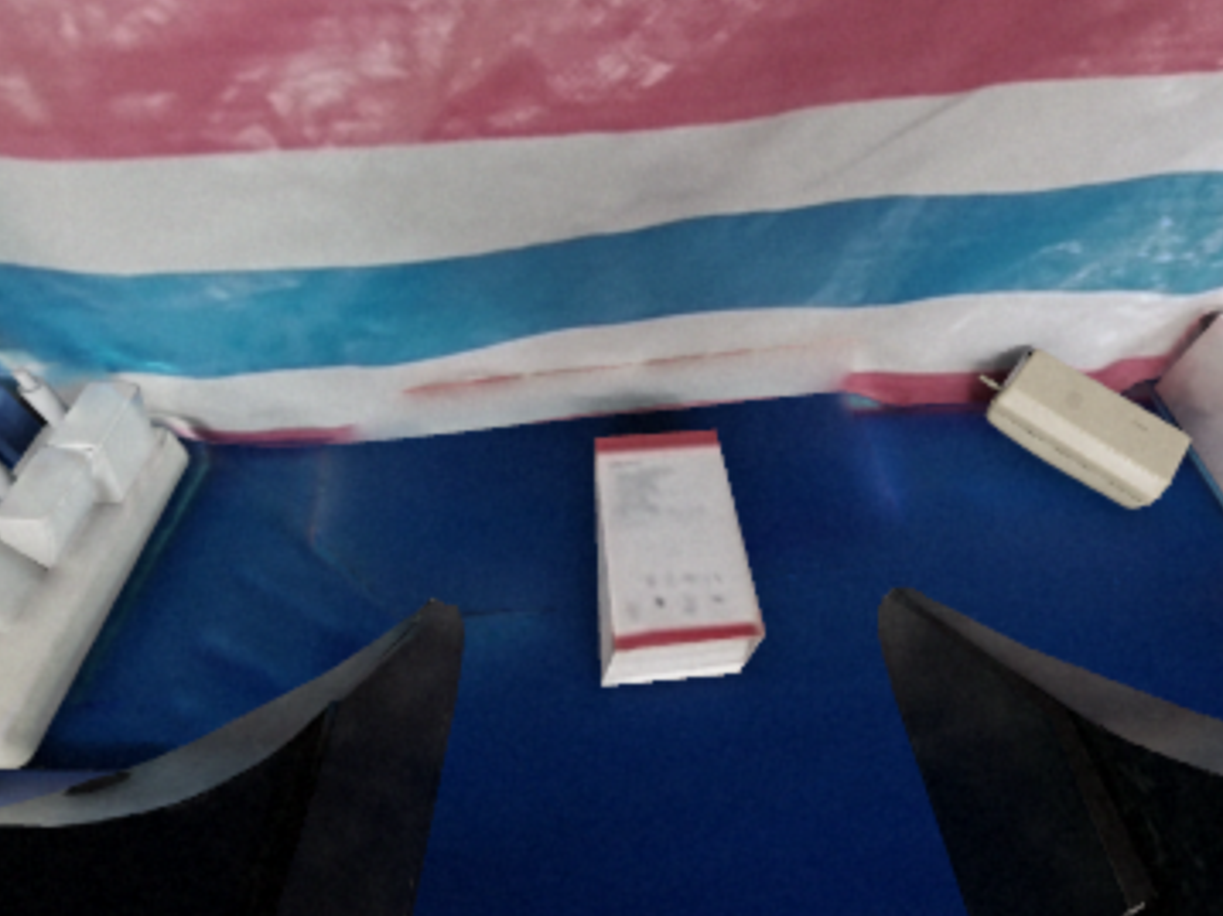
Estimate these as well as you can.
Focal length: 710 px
Question: Test: the white box seen at 667,572 width greater than 40 mm?
Answer: Yes

Question: What's the physical length of the white box seen at 667,572? In millimetres, please.
Answer: 129 mm

